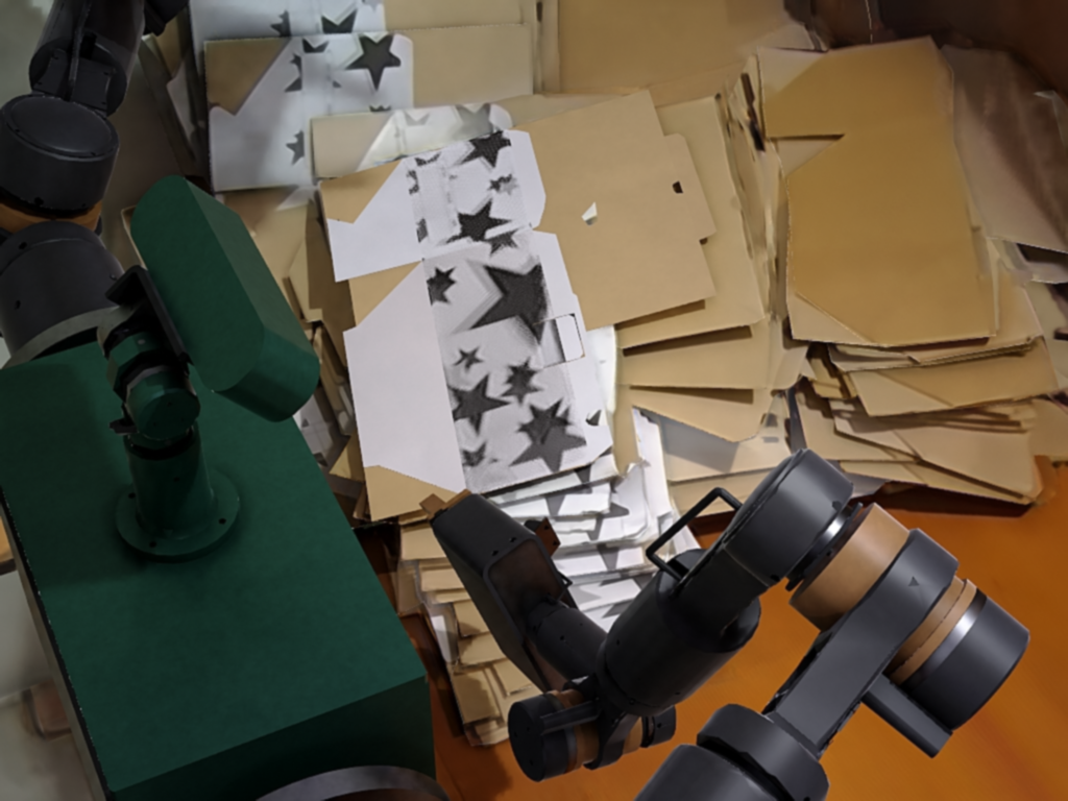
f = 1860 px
Question: What's the actual width of the brown cardboard sheet at column 859, row 226?
Answer: about 0.17 m

